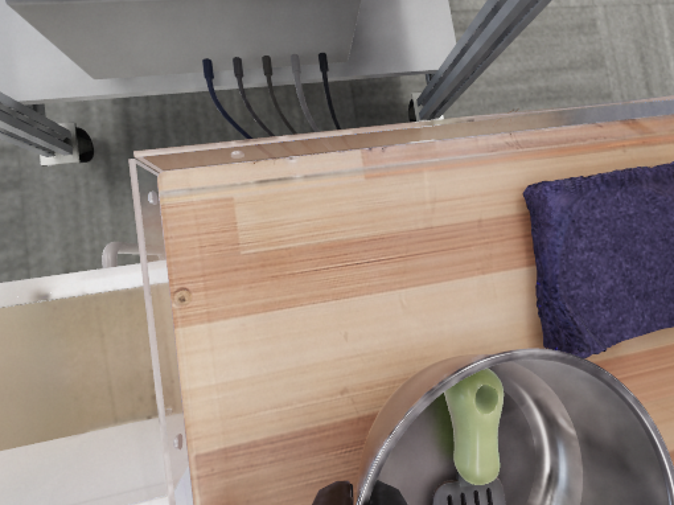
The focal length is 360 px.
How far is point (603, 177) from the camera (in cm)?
20.3
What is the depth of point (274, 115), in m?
0.718
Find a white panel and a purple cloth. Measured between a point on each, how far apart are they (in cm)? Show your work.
White panel: at (93, 279), depth ≈ 24.3 cm
Purple cloth: at (600, 241), depth ≈ 19.9 cm
Offset in the image plane ≈ 31.1 cm
Depth offset = 24.3 − 19.9 = 4.4 cm
Straight-line distance = √(offset in the image plane² + depth offset²) = √(31.1² + 4.4²) = 31.4 cm
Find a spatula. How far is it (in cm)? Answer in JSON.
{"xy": [483, 405], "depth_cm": 14.8}
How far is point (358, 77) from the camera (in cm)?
55.7
